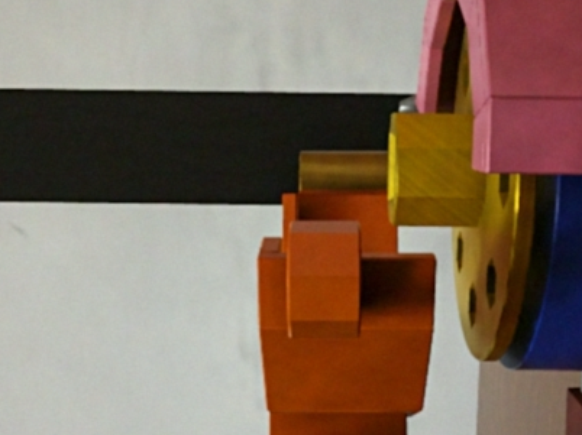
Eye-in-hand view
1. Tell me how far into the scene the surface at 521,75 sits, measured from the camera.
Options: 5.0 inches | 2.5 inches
5.0 inches
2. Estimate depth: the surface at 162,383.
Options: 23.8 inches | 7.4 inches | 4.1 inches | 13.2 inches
23.8 inches
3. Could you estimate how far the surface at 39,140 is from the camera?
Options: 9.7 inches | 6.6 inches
9.7 inches
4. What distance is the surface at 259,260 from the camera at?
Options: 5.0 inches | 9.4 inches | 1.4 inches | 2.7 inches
5.0 inches
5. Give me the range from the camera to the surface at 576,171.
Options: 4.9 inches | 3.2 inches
4.9 inches
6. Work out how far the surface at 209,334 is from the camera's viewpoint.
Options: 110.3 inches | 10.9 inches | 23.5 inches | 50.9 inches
23.5 inches
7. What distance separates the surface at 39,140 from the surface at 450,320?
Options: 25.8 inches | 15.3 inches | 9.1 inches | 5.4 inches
15.3 inches
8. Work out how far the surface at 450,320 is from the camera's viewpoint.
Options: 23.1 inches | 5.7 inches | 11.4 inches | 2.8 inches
23.1 inches
